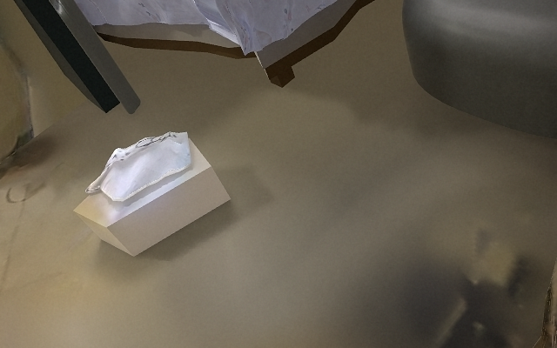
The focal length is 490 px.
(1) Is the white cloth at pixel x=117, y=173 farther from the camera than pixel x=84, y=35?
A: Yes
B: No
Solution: B
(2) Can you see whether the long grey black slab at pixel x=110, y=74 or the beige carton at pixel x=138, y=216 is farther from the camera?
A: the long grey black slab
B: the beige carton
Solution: A
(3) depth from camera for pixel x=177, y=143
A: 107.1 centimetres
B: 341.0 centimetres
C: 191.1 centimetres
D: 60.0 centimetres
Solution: A
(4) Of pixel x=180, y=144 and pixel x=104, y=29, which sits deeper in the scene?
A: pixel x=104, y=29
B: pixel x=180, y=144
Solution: A
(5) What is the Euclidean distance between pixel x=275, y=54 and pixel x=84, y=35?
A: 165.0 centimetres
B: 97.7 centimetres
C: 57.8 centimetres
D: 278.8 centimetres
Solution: C
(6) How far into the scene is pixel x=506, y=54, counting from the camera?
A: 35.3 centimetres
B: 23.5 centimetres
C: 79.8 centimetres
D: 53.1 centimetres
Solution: C
